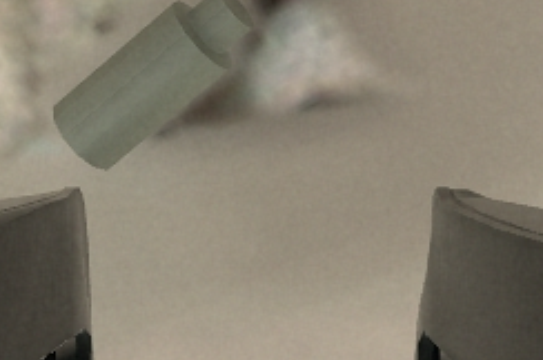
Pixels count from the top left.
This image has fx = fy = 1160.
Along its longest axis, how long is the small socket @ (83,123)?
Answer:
It measures roughly 0.065 meters.
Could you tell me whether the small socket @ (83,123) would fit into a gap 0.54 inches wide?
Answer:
no
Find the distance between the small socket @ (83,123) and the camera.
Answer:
Estimated at 0.336 meters.
